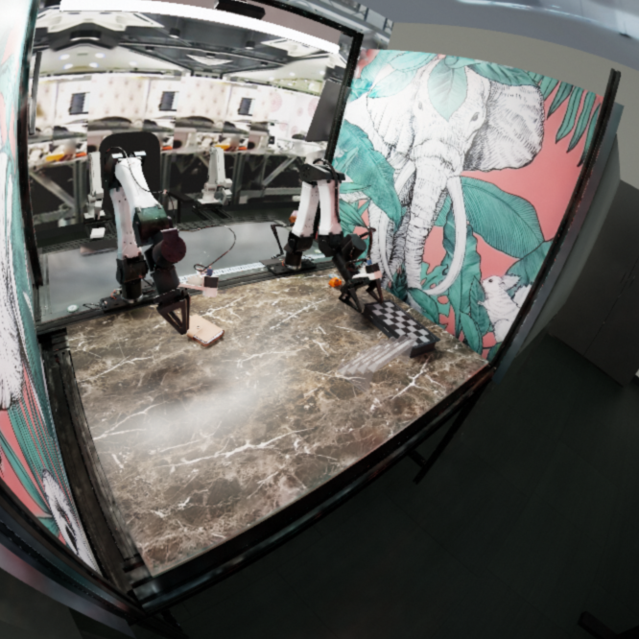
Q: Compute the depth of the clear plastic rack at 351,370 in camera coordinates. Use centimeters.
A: 84.6 centimeters.
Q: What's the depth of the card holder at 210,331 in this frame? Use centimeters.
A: 88.6 centimeters.
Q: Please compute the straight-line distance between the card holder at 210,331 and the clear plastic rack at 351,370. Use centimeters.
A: 37.8 centimeters.
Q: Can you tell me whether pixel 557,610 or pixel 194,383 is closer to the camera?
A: Pixel 194,383.
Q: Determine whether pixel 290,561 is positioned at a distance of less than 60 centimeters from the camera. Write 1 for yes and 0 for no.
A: 0
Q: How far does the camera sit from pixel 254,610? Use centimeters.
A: 88.9 centimeters.
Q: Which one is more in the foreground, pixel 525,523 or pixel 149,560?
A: Pixel 149,560.
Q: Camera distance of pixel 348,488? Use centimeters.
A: 62.4 centimeters.
